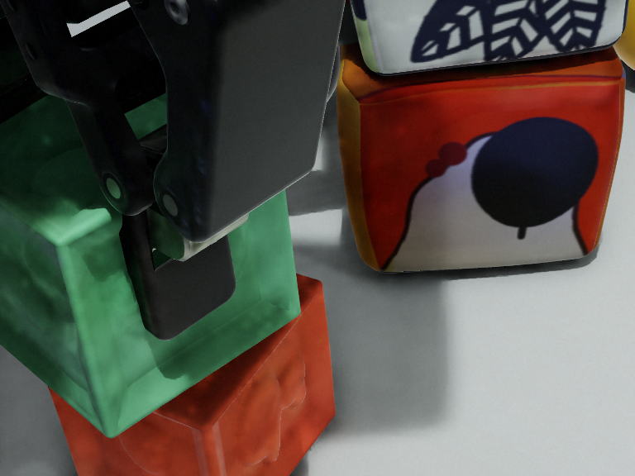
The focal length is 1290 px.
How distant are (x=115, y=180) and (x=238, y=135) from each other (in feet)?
0.130

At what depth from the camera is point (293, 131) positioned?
0.214 meters

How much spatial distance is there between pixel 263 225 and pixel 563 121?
126mm

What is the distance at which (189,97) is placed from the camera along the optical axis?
0.634ft

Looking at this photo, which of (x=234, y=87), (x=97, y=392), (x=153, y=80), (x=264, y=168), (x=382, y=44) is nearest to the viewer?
(x=234, y=87)

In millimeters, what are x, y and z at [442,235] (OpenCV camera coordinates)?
(38, -1, 396)

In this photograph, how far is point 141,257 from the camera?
24.9 centimetres

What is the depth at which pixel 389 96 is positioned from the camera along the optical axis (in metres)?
0.362

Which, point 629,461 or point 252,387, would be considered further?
point 629,461

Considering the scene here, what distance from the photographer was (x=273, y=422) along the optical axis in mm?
341

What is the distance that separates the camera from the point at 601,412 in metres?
0.368

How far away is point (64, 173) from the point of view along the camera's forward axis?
25.6cm

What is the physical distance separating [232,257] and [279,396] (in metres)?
0.076

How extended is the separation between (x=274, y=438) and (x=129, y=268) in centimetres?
10.4

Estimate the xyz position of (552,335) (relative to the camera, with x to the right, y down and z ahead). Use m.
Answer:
(0.071, 0.030, 0.391)

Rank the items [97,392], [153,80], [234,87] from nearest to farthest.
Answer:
[234,87], [153,80], [97,392]

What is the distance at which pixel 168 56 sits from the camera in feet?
0.630

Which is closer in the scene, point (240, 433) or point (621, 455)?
point (240, 433)

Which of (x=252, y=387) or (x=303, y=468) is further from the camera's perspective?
(x=303, y=468)

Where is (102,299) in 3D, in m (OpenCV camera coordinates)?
(-0.042, 0.012, 0.256)

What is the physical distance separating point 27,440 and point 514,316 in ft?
0.496

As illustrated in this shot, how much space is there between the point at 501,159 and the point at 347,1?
6.9cm

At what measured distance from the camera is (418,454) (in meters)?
0.362
